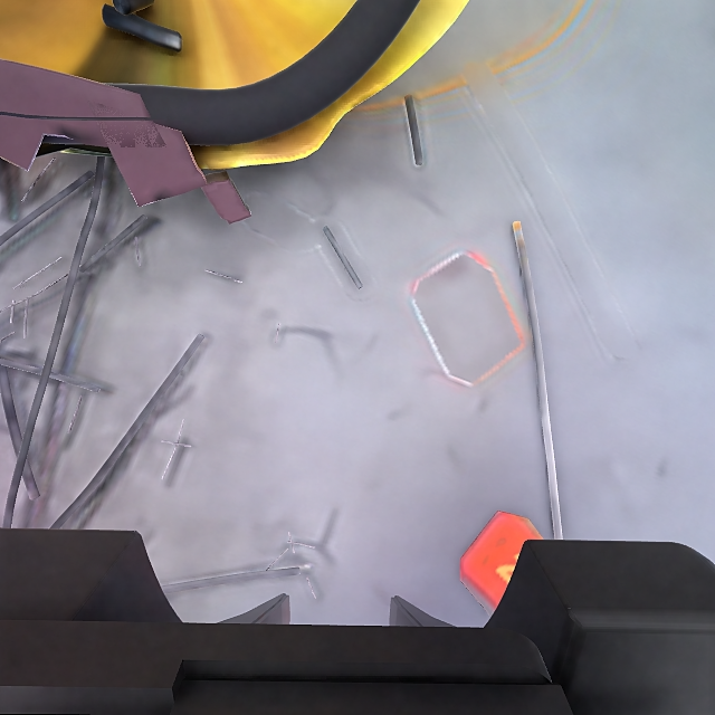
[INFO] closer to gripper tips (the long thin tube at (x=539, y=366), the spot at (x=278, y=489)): The spot at (x=278, y=489)
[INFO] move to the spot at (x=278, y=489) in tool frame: Left 36 millimetres, down 19 millimetres, forward 86 millimetres
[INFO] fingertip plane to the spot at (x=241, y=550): 70 millimetres
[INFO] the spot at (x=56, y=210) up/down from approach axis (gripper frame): Up 123 millimetres
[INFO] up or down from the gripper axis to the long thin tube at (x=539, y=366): Up
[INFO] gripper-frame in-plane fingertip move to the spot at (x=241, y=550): Left 55 millimetres, down 45 millimetres
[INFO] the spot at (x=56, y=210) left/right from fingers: Left 139 millimetres
